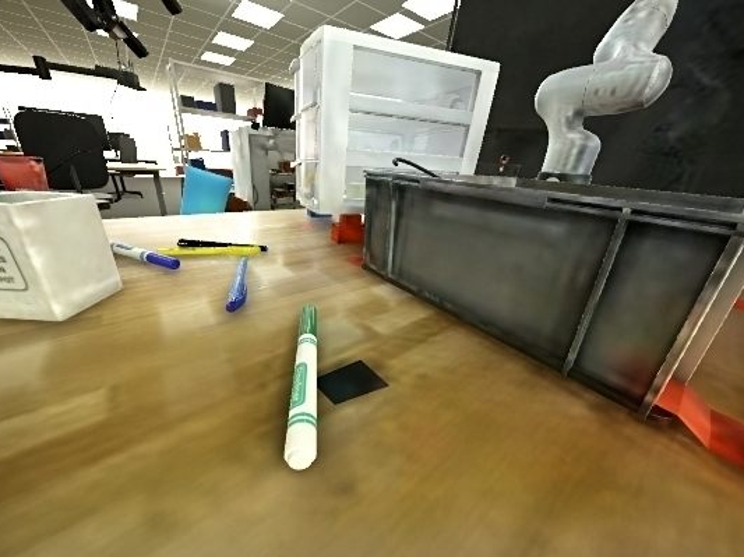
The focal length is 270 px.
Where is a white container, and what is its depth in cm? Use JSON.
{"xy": [27, 242], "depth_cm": 19.6}
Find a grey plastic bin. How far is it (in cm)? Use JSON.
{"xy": [595, 318], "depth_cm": 18.1}
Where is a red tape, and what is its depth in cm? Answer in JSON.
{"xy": [727, 430], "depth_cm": 16.1}
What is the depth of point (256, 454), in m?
0.133
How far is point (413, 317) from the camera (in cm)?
26.2
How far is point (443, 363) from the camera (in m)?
0.203
